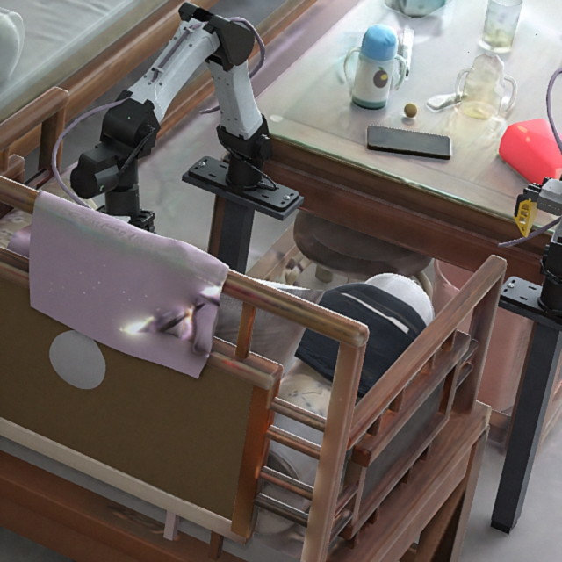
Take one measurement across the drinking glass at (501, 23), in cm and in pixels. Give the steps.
Real size ~ 6.5 cm
Endpoints: (484, 21), (516, 26)
Size in the image = sqrt((516 - 484)**2 + (26 - 21)**2) = 32 px
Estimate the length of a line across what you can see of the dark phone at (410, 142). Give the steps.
Real size ~ 15.8 cm
Endpoints: (367, 136), (450, 149)
Size in the image = sqrt((450 - 367)**2 + (149 - 136)**2) = 84 px
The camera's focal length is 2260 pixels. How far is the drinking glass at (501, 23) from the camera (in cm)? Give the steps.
Depth = focal length * real size / size in the image = 2260 * 6.5 / 32 = 459.1 cm
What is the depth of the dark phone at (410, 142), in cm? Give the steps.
Depth = focal length * real size / size in the image = 2260 * 15.8 / 84 = 425.1 cm
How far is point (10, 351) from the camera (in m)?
3.377
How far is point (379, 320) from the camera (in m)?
3.560
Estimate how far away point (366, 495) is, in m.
3.425
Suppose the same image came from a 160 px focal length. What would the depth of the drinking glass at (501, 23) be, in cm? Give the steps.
Depth = focal length * real size / size in the image = 160 * 6.5 / 32 = 32.5 cm
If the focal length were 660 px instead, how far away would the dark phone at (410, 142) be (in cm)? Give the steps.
Depth = focal length * real size / size in the image = 660 * 15.8 / 84 = 124.1 cm
